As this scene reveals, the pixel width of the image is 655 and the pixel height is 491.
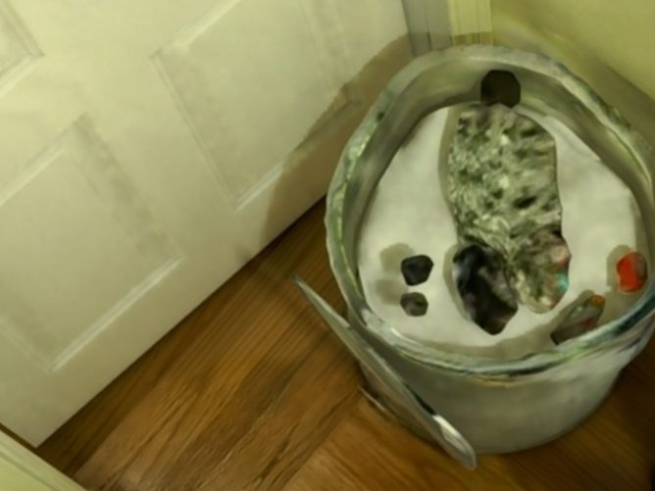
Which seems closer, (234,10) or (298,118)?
(234,10)

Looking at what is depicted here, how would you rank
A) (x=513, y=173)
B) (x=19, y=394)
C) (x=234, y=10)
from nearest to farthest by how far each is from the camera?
1. (x=234, y=10)
2. (x=513, y=173)
3. (x=19, y=394)

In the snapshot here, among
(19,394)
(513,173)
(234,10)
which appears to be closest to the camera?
(234,10)

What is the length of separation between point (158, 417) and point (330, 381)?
0.885 ft

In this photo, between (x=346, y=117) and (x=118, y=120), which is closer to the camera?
(x=118, y=120)

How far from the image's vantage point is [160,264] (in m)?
2.850

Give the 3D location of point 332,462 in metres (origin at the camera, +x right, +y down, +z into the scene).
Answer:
(0.008, 0.326, 3.000)

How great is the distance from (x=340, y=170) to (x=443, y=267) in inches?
8.52

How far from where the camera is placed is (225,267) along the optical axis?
119.40 inches

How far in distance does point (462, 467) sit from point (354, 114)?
0.552 metres

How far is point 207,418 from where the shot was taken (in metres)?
3.040

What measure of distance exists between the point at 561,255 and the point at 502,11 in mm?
396

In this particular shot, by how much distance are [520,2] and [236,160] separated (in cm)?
44.3

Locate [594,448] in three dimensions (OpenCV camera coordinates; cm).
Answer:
(39.8, 30.2, 296.2)

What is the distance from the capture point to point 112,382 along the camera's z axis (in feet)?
10.081

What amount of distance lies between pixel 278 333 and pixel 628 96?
2.278ft

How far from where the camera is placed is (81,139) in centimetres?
236.9

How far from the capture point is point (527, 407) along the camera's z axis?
9.086 ft

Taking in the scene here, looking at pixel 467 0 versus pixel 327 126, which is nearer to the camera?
pixel 467 0

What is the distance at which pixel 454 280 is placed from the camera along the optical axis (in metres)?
2.662

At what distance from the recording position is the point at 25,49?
210.0cm

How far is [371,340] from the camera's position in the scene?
2.821 meters

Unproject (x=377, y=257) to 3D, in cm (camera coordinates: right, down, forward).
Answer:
(6.8, 1.6, 274.8)
